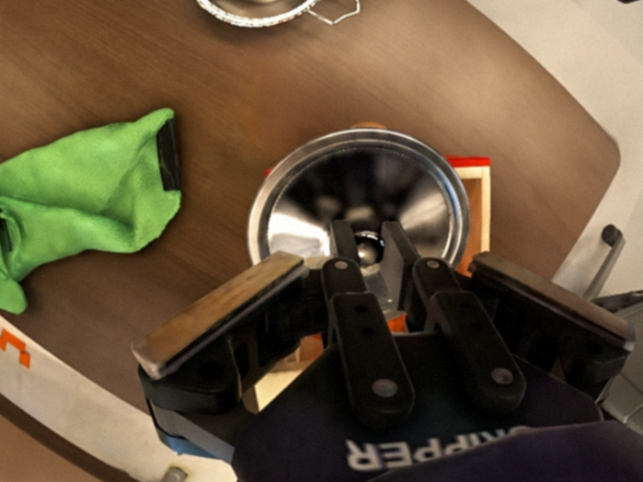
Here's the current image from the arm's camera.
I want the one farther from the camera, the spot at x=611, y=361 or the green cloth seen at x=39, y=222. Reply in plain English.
The more distant is the green cloth seen at x=39, y=222.
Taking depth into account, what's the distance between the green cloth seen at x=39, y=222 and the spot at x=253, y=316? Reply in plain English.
Around 262mm, point to point.
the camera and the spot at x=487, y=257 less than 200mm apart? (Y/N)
Y.
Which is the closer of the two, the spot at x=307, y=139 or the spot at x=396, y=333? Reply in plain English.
Pretty sure it's the spot at x=396, y=333.
